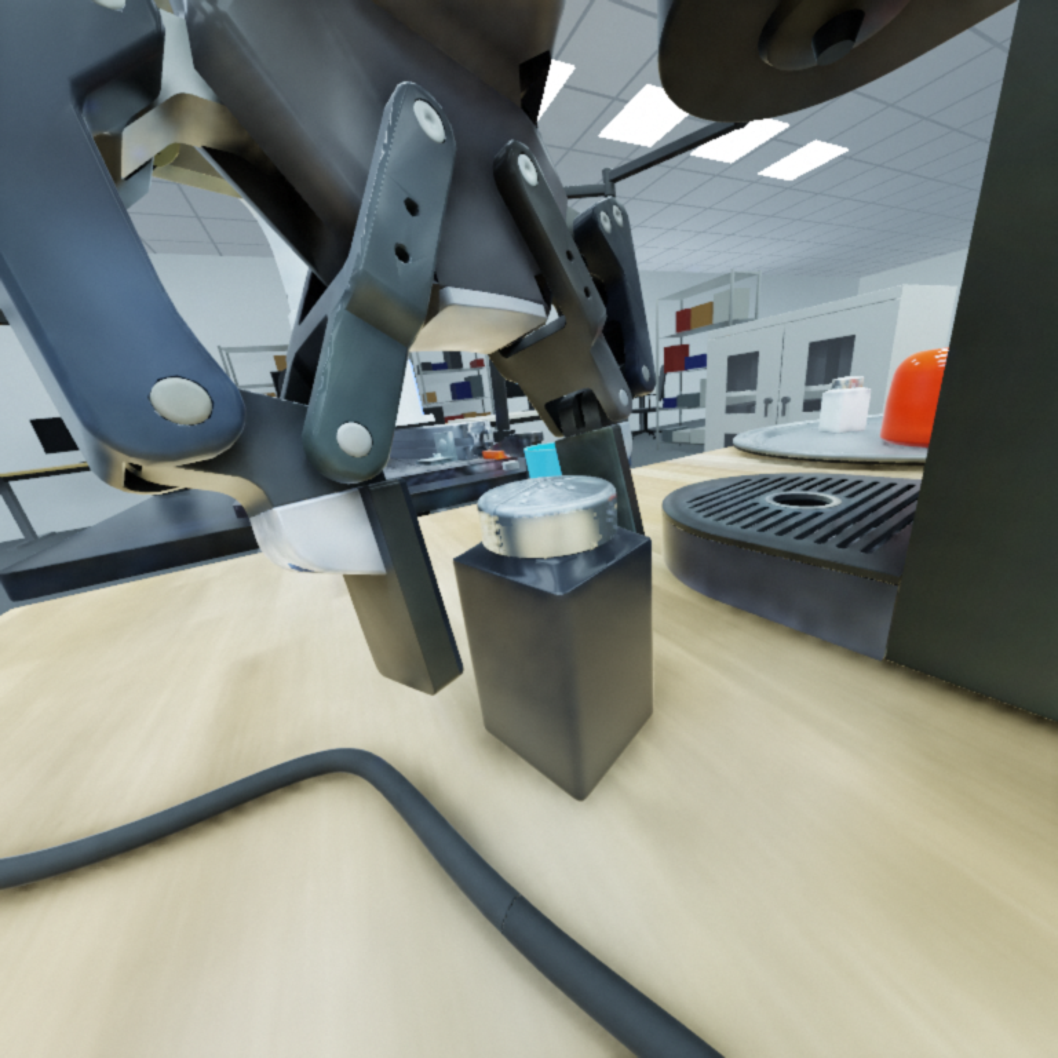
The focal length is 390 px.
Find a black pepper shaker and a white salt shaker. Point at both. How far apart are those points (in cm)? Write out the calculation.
Black pepper shaker: at (566, 591), depth ≈ 7.1 cm
White salt shaker: at (847, 391), depth ≈ 47.3 cm
Gap in the image plane ≈ 41.9 cm
Depth gap = 47.3 − 7.1 = 40.2 cm
Total distance = √(gap in the image plane² + depth gap²) = √(41.9² + 40.2²) = 58.1 cm
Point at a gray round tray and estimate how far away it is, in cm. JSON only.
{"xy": [813, 441], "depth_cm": 46.0}
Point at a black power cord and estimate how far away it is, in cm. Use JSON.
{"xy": [422, 817], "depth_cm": 8.1}
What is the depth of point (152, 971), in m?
0.068
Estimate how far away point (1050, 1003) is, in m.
0.054
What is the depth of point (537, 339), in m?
0.108
